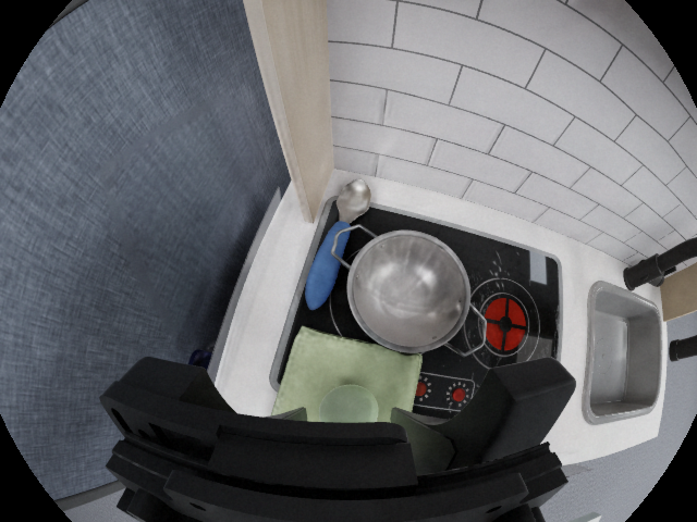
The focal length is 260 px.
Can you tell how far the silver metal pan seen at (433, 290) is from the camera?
It's about 22.0 centimeters away.

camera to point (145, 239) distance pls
Depth: 17.6 centimeters.

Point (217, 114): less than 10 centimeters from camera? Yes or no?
No

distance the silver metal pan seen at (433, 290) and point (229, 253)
roughly 26.3 centimeters

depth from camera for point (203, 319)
Looks like 29.3 centimeters.

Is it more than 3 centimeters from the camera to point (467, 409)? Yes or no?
Yes

